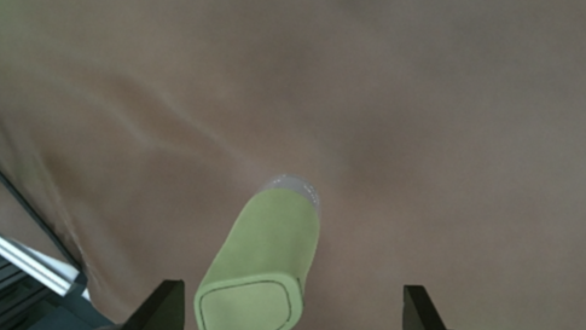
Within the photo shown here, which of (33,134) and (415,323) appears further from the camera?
(33,134)

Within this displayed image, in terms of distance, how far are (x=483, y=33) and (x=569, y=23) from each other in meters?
0.09

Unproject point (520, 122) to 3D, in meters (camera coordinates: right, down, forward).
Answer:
(0.246, -0.046, 0.394)

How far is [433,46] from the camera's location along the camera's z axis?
39.2 centimetres

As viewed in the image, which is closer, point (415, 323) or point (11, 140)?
point (415, 323)

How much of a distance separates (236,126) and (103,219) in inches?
7.26

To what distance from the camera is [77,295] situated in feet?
4.27

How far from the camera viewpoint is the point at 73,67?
1.408ft

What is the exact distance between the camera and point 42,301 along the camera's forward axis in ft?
4.24

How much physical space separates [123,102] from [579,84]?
1.606 feet

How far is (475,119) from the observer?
39.8 cm

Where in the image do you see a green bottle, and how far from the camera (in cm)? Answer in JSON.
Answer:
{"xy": [301, 185], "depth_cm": 37.5}

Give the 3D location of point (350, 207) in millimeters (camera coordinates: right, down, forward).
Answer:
(66, 47, 424)

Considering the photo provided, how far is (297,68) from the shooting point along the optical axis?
0.41 m

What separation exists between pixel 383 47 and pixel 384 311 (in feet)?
0.97

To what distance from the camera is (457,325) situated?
433 millimetres

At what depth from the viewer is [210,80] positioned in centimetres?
41.8

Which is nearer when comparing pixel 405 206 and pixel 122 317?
pixel 405 206
